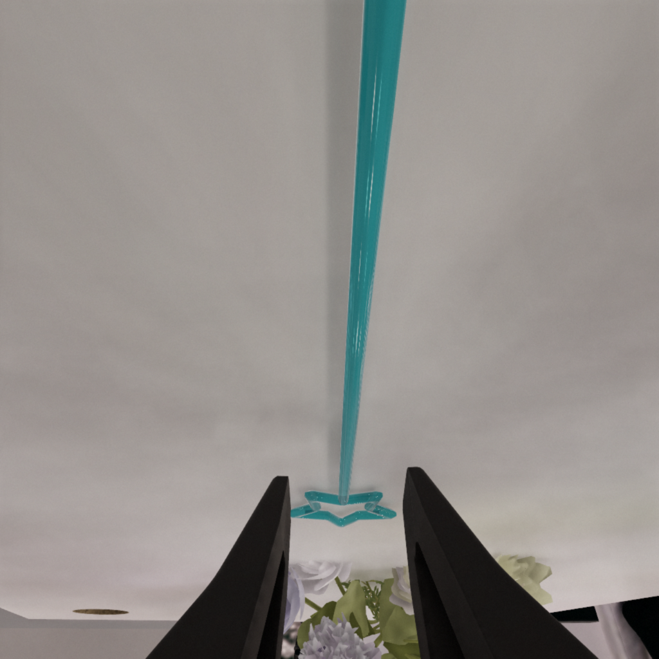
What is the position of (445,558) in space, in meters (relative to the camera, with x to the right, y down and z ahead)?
(0.018, 0.036, 0.068)

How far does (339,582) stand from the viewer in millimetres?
299

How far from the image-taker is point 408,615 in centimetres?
29.8

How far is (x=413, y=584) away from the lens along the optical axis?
0.299ft

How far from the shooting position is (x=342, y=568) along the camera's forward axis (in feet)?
0.91

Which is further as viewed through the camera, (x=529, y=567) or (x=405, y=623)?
(x=405, y=623)

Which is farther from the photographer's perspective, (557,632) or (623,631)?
(623,631)

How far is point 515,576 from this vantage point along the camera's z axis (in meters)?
0.26

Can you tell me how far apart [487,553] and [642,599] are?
77.0cm

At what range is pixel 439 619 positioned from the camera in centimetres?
8.3

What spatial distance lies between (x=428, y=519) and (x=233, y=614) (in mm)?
36

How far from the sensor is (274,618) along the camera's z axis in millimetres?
85

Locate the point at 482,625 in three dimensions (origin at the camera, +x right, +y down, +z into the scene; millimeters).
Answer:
(19, 37, 55)

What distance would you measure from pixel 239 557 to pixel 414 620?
28.0 centimetres

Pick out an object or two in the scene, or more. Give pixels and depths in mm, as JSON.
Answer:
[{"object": "teal star-topped stick", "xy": [376, 139], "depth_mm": 50}]

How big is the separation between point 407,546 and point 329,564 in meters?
0.20

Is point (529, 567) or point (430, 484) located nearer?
point (430, 484)

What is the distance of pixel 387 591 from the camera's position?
32.1 cm
